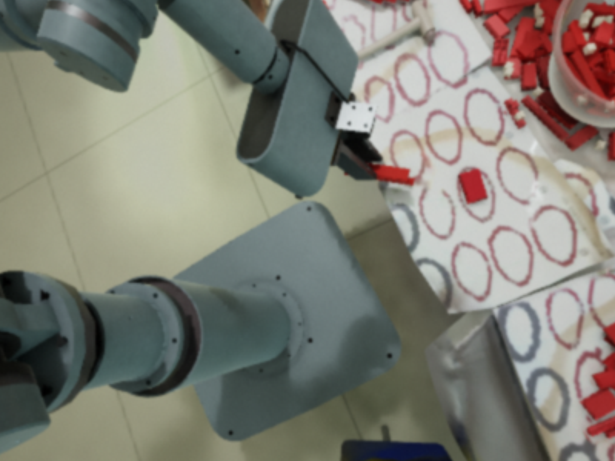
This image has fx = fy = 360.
distance from camera to the white template sheet at 566,364, in cm? Tell me briefly.
42.1 cm or so.
The spot at pixel 581,149 is how far from the camera, in cm? Tell me briefly.
The camera is 49.0 cm from the spot at pixel 581,149.
Is the spot at pixel 79,83 in front of the spot at pixel 458,271, as seen from the camera?
No.
The spot at pixel 154,215 further away than the spot at pixel 460,205?
Yes.
please estimate depth for the spot at pixel 523,351
[cm] Tell me briefly.
Its depth is about 43.2 cm.
distance from the spot at pixel 581,149 to the white template sheet at 566,364, in cm? Tell me briefly.
Around 26.2 cm, point to point.
